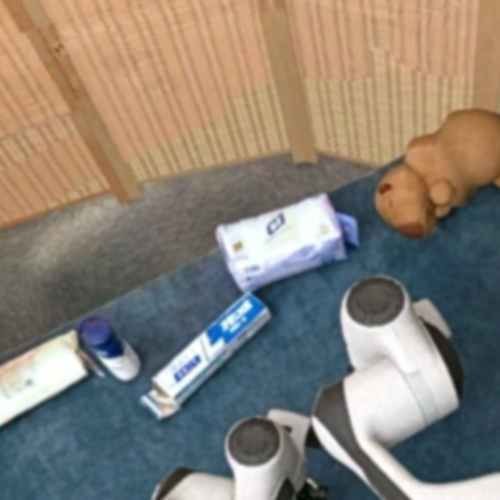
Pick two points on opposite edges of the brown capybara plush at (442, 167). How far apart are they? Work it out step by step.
Physical size ≈ 14.7 cm
Opposite edges: (424, 135), (464, 205)
Apparent size = √((464 − 424)² + (205 − 135)²) = 81 px
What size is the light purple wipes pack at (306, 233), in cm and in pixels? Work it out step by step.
Physical size ≈ 23.2 cm
Opposite edges: (226, 261), (350, 218)
Apparent size = √((350 − 226)² + (261 − 218)²) = 131 px
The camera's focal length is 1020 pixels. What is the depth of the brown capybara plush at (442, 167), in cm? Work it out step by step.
Distance from the camera = focal length × physical size / apparent size = 1020 × 14.7 / 81 = 185.1 cm
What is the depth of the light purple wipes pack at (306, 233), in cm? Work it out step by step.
Distance from the camera = focal length × physical size / apparent size = 1020 × 23.2 / 131 = 180.6 cm
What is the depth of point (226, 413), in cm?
178.2
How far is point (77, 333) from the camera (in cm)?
186.1
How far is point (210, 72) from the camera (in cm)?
242.0
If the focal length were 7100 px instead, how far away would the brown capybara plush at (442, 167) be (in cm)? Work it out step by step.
Distance from the camera = focal length × physical size / apparent size = 7100 × 14.7 / 81 = 1288.5 cm
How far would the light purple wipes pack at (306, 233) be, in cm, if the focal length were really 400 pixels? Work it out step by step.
Distance from the camera = focal length × physical size / apparent size = 400 × 23.2 / 131 = 70.8 cm
